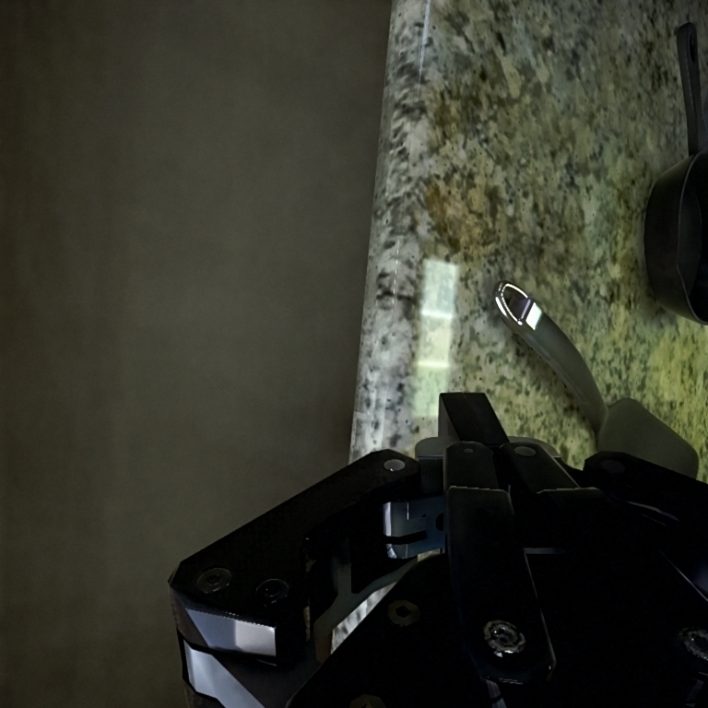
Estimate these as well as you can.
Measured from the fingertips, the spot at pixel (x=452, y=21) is 9.5 in away.
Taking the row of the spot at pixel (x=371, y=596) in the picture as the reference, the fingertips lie above it.
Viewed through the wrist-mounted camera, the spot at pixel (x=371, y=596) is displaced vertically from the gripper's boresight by 5.5 in down.
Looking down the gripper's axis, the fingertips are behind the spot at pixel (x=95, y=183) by 7.6 in.
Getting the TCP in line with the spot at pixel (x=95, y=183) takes 8.2 in to the left and 3.0 in up.
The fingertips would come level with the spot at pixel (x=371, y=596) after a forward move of 2.8 in.
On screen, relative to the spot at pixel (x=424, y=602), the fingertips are higher.
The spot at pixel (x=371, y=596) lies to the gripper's left.
